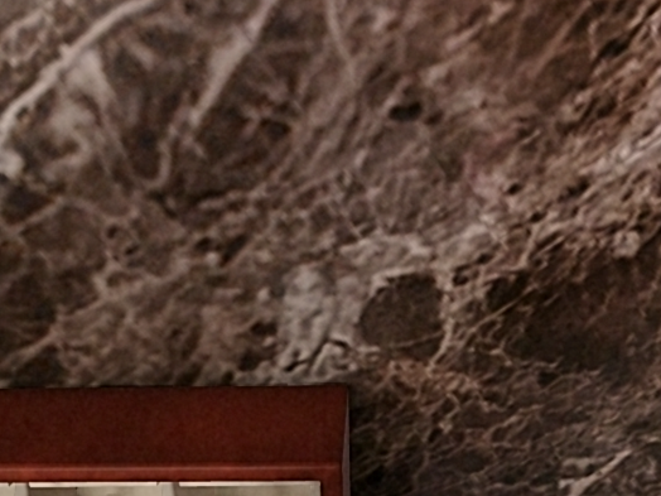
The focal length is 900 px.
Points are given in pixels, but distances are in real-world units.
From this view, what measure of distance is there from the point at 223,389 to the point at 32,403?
34 millimetres

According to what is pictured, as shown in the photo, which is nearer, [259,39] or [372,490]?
[259,39]

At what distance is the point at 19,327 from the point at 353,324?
60 millimetres

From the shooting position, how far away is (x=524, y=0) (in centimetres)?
13.7

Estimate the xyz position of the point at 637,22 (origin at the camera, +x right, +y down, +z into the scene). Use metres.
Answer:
(0.047, -0.035, 0.138)

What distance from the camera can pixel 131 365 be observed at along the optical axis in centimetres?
16.7

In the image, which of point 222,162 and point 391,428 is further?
point 391,428

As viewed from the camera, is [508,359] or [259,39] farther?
[508,359]

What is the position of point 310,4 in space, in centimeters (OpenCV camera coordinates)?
(-0.3, -3.7, 13.9)

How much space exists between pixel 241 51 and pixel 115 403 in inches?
2.63

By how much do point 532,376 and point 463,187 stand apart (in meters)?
0.040

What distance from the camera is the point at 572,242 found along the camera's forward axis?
15.3 centimetres

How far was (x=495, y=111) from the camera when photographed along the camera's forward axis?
0.144 metres

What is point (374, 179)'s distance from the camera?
15.0 centimetres

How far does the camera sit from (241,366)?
0.166m

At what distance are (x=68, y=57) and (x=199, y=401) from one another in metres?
0.063

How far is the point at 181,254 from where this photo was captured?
15.7cm

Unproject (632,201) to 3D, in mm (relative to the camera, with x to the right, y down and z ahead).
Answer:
(51, -8, 149)

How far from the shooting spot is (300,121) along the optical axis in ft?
0.481

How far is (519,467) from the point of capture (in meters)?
0.173
